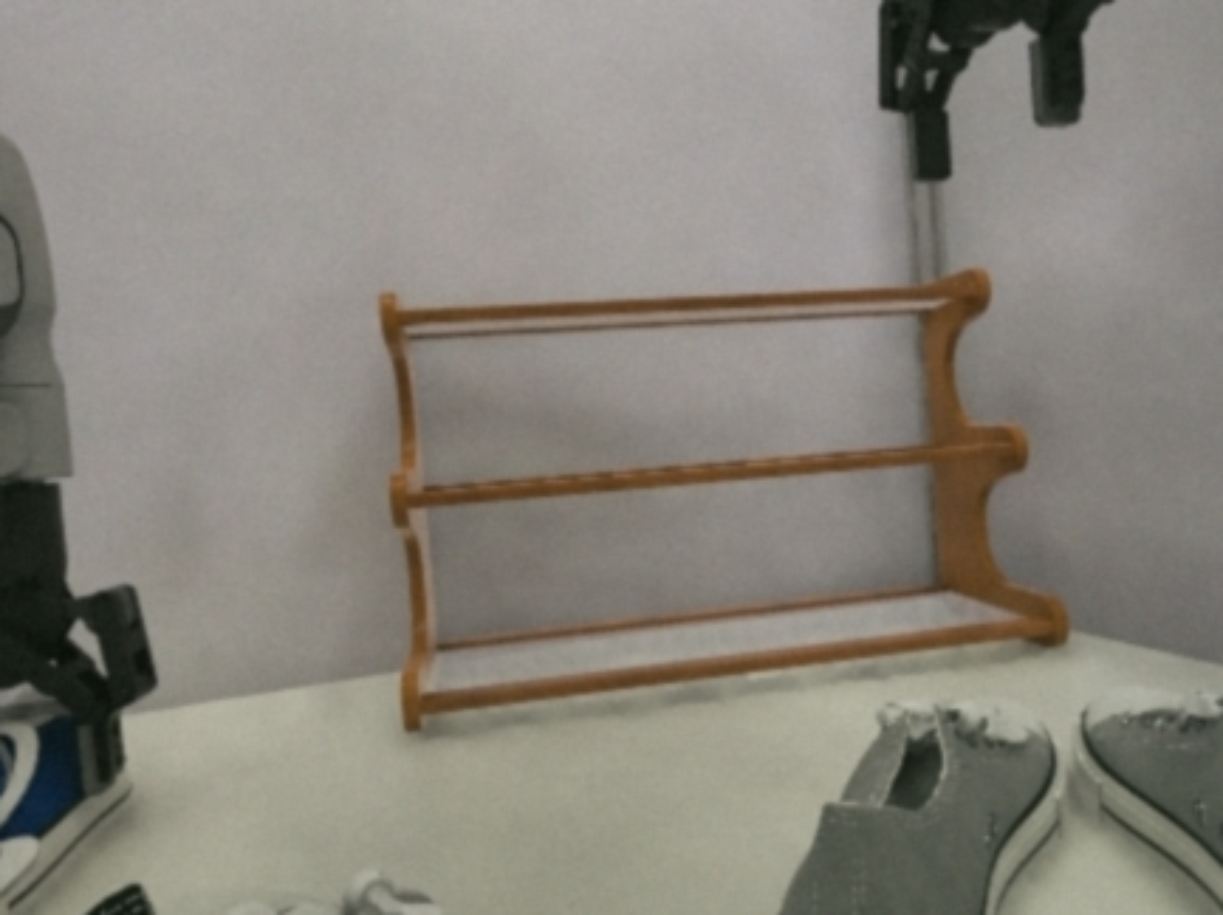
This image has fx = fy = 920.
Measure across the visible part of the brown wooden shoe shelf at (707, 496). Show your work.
Real size ≈ 49.8 cm
Endpoints: (392, 514), (1008, 479)
Size in the image = sqrt((1008 - 392)^2 + (514 - 479)^2) = 617 px
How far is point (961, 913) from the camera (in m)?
0.29
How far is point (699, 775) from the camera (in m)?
0.51
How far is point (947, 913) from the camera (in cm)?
27.9
